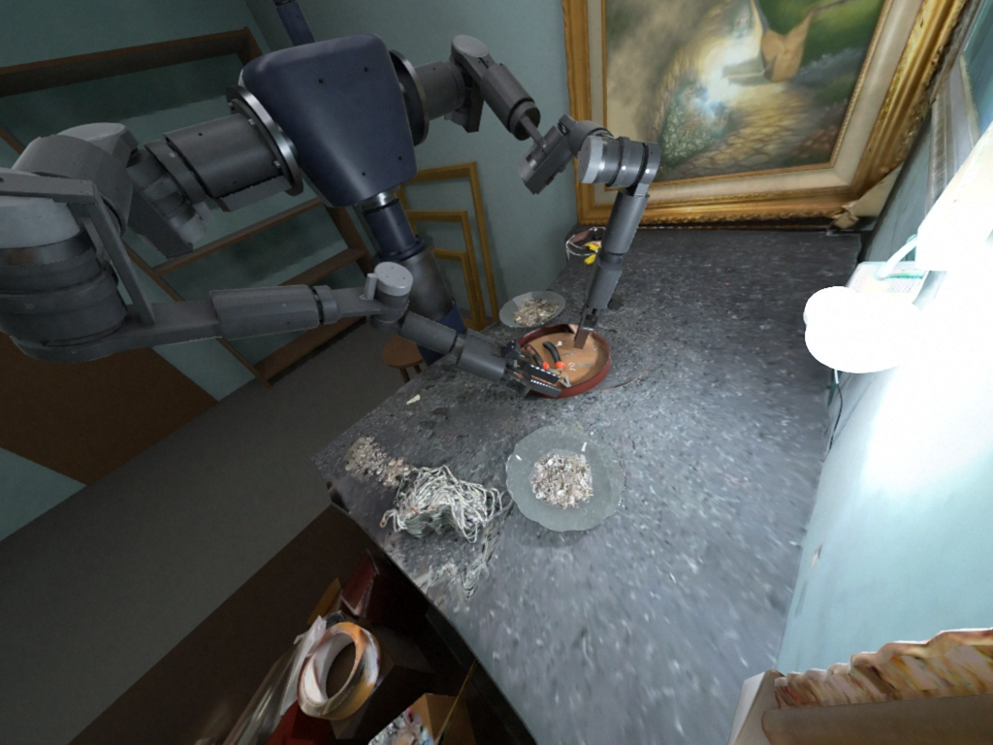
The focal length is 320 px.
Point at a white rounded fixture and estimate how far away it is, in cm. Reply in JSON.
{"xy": [890, 334], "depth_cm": 25.8}
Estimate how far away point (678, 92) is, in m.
0.881
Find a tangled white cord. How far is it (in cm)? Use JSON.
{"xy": [455, 509], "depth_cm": 48.8}
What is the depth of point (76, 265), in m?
0.261
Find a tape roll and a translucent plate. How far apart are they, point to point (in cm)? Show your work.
Tape roll: at (305, 689), depth ≈ 42.7 cm
Translucent plate: at (551, 295), depth ≈ 91.0 cm
Offset across the image ≈ 77.2 cm
Depth offset = 91.0 − 42.7 = 48.3 cm
Straight-line distance = √(offset across the image² + depth offset²) = √(77.2² + 48.3²) = 91.1 cm
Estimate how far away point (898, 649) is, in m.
0.090
